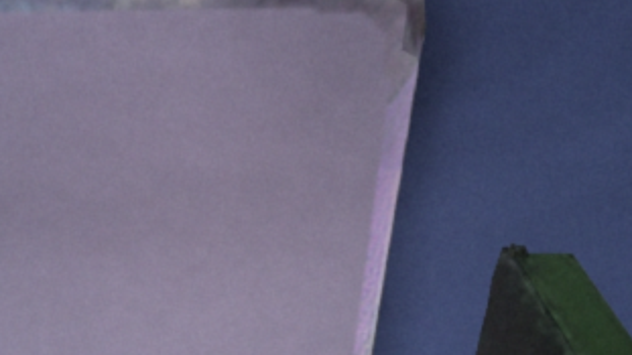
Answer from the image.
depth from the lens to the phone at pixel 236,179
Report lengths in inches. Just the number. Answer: 4.2
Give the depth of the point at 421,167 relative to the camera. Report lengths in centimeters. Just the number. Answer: 11.9
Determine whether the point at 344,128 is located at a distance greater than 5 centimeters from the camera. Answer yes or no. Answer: yes
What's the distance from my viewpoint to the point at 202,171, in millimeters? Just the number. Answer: 105
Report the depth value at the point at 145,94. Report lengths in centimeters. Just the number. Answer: 9.7
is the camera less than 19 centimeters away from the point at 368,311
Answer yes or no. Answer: yes
